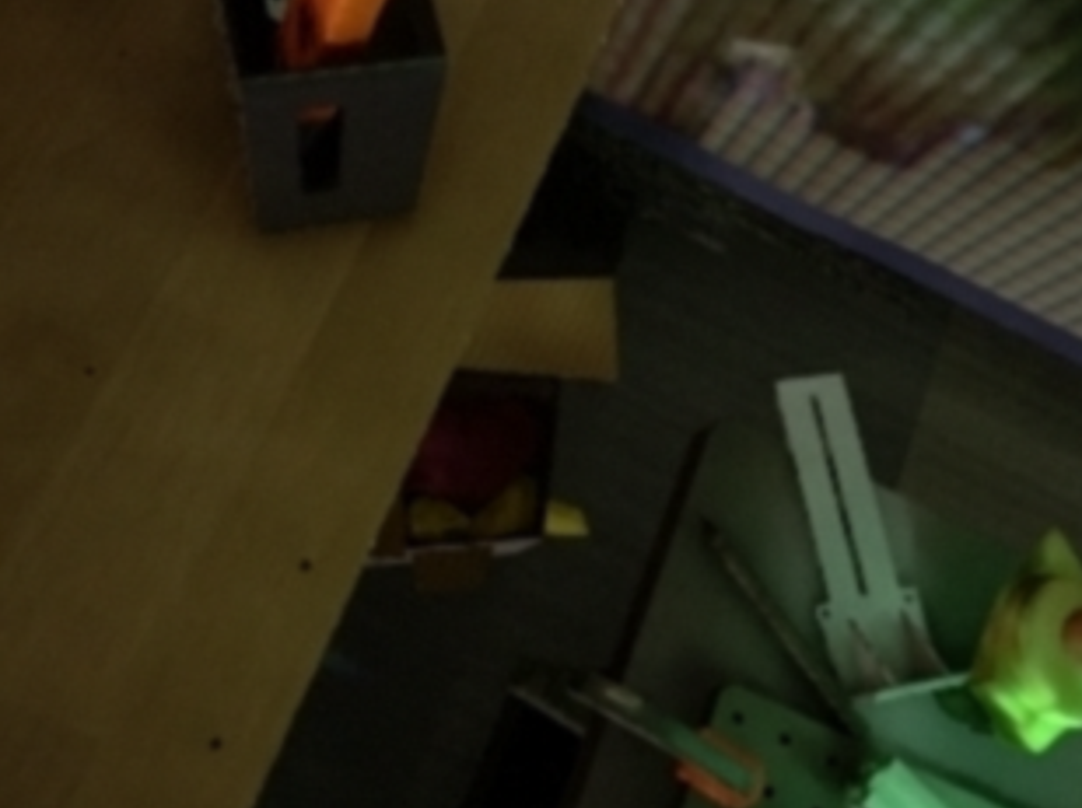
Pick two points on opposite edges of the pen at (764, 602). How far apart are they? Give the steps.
True size: about 13.2 cm
Edge pixels: (700, 516), (866, 737)
Apparent size = sqrt((866 - 700)^2 + (737 - 516)^2) = 276 px
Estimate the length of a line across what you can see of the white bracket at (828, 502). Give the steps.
True size: about 17.4 cm
Edge pixels: (776, 381), (910, 693)
Apparent size = sqrt((910 - 776)^2 + (693 - 381)^2) = 340 px
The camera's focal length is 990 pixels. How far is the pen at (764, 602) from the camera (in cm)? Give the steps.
Depth = focal length * true size / apparent size = 990 * 13.2 / 276 = 47.3 cm
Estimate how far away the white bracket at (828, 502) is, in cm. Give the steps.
Depth = focal length * true size / apparent size = 990 * 17.4 / 340 = 50.7 cm
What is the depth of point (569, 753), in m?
0.60
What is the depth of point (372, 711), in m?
1.25
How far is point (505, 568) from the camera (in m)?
1.33
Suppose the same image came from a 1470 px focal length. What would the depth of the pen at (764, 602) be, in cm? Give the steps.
Depth = focal length * true size / apparent size = 1470 * 13.2 / 276 = 70.3 cm
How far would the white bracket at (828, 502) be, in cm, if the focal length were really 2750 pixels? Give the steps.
Depth = focal length * true size / apparent size = 2750 * 17.4 / 340 = 140.7 cm
